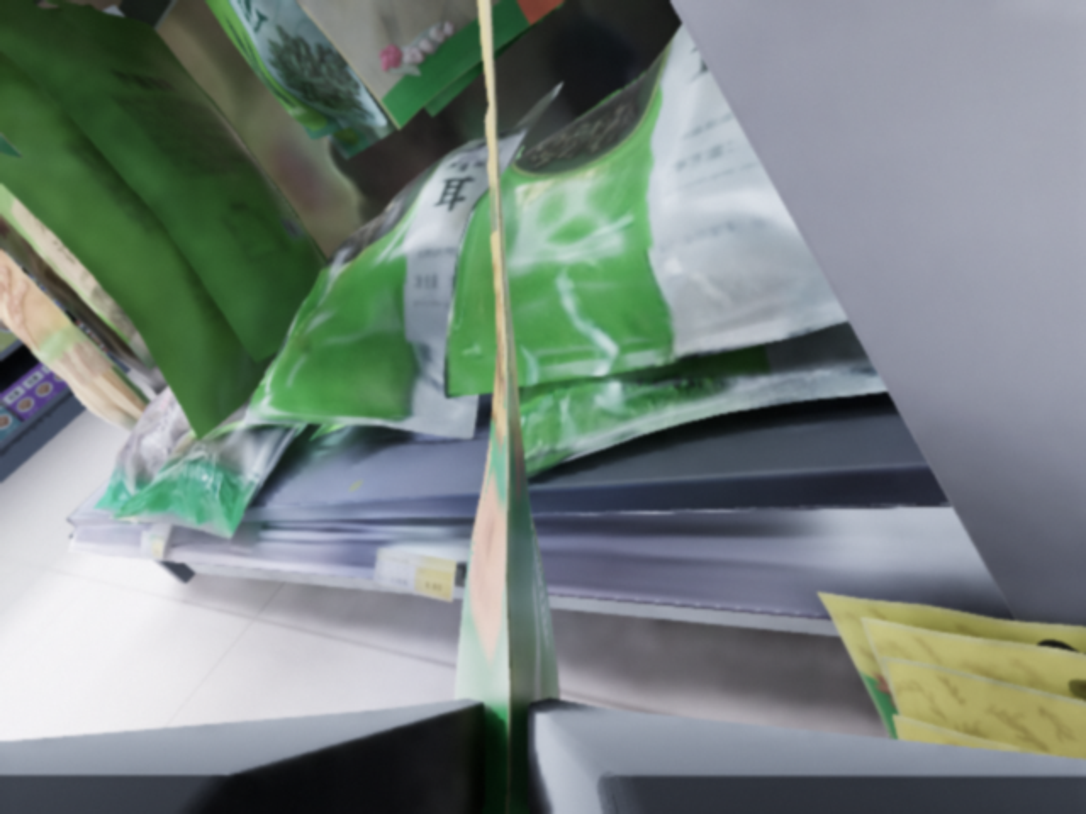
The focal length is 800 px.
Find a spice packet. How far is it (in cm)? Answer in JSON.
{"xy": [996, 660], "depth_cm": 20.8}
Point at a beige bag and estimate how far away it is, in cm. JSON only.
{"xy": [77, 353], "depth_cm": 93.3}
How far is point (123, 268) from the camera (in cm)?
56.8
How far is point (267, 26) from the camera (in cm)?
46.2
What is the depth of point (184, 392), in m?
0.589
